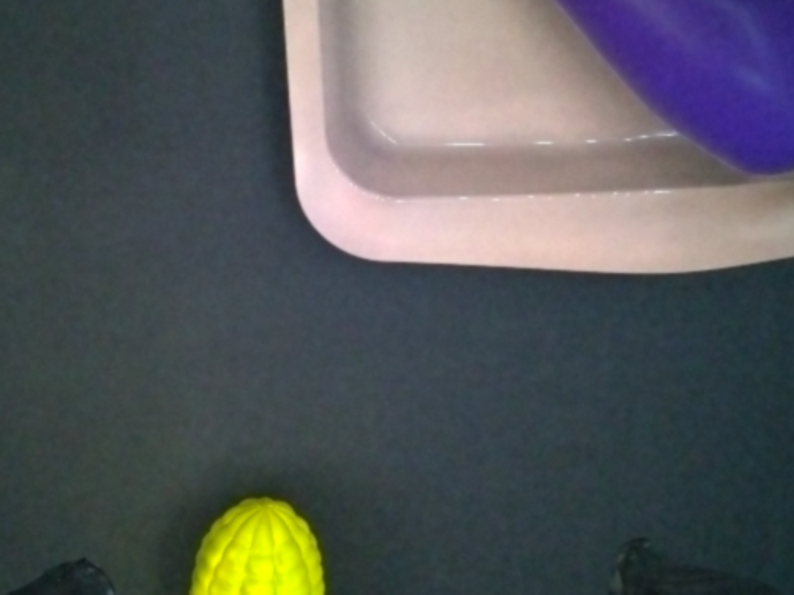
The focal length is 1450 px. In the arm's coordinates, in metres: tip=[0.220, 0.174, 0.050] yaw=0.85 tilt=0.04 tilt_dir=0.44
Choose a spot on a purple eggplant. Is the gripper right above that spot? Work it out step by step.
Purple eggplant: pixel (767, 103)
Going straight down, the gripper lands at: (283, 135)
Offset right in the picture ≈ 0.078 m
Offset up in the picture ≈ 0.018 m
Picture right, in the arm's axes = (cos(yaw), sin(yaw)) = (cos(0.85), sin(0.85)) = (0.660, 0.751)
Picture up, in the arm's axes = (-sin(yaw), cos(yaw)) = (-0.751, 0.660)
Move = offset right × picture right + offset up × picture up = 0.078 × (0.660, 0.751) + 0.018 × (-0.751, 0.660) = (0.038, 0.070) m
Target = tip + move = (0.220, 0.174) + (0.038, 0.070) = (0.258, 0.244) m
Distance to move = √(0.038² + 0.070²) = 0.080 m
Lined up (within 0.02 m)? 0.080 ≥ 0.02, so no
